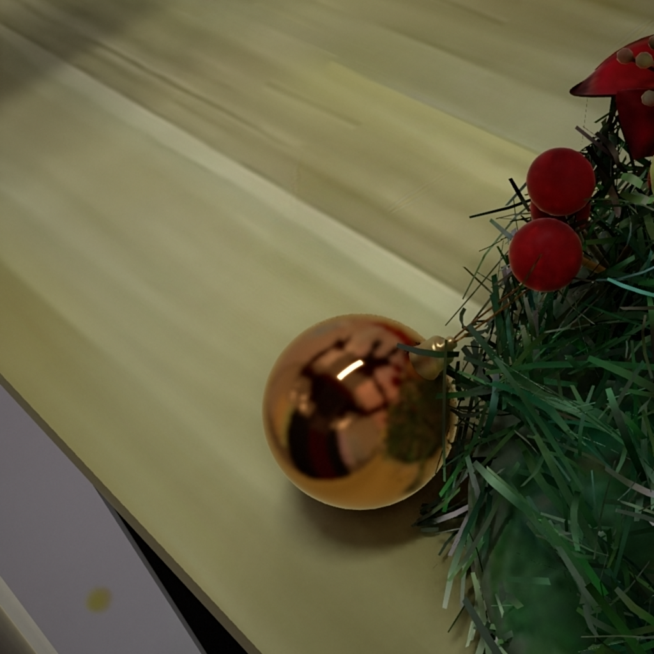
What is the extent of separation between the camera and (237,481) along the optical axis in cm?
38.5

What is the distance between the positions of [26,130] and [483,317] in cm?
25.0

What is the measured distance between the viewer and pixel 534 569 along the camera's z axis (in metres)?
0.300

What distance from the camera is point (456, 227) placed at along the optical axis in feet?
1.431

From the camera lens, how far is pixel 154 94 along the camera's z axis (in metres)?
0.563

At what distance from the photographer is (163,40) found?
23.43 inches

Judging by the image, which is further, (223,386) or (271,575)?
(223,386)

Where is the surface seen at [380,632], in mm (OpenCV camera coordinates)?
(12, 70, 332)

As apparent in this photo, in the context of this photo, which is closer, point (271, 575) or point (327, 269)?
point (271, 575)

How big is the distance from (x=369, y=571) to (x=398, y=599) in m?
0.012

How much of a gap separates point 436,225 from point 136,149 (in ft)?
0.474

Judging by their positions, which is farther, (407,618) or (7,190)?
(7,190)

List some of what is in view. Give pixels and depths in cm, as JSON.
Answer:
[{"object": "green wreath", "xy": [525, 508], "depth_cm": 29.7}]

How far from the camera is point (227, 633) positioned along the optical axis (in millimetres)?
913

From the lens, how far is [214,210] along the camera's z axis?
487 mm

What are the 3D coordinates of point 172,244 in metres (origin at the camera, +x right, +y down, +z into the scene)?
(-0.051, -0.027, 0.481)

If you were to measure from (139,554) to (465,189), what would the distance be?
1.586 ft

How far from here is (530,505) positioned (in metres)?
0.299
